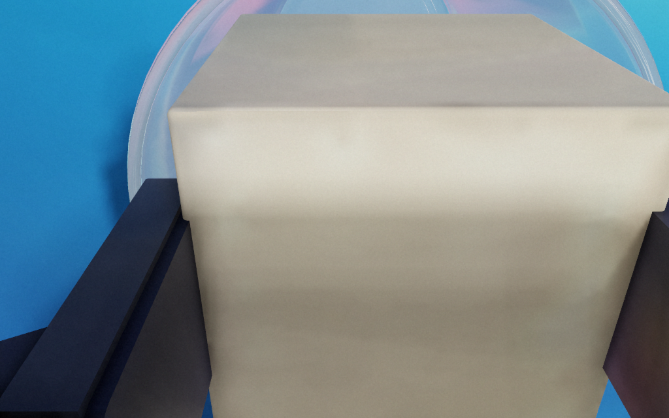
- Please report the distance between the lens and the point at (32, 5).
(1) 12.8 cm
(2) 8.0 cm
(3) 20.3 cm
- (3)
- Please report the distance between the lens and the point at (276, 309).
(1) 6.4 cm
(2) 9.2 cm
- (1)
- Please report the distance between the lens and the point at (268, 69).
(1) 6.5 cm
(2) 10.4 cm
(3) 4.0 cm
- (1)
